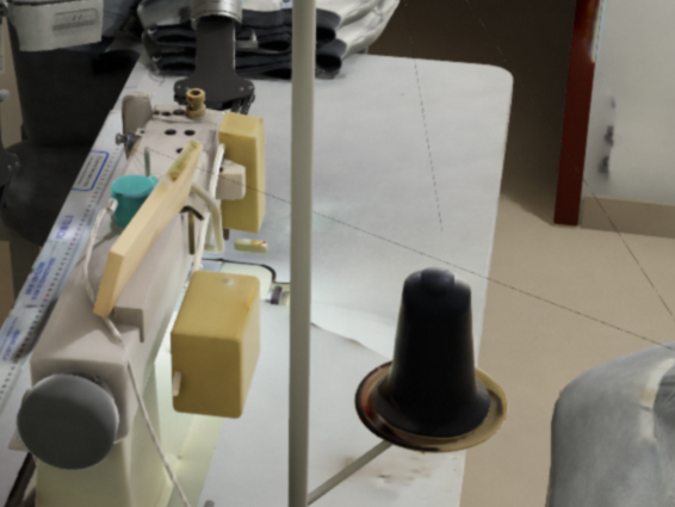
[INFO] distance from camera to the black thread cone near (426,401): 4.9 ft
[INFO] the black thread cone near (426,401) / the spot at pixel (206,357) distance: 0.7 ft
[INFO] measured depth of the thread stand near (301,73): 4.0 ft
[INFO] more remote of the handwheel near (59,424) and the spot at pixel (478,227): the spot at pixel (478,227)
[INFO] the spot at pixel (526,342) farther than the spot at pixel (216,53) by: 4.0 ft
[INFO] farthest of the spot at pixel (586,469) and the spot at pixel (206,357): the spot at pixel (586,469)
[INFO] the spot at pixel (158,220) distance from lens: 5.2 ft
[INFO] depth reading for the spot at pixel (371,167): 7.1 ft
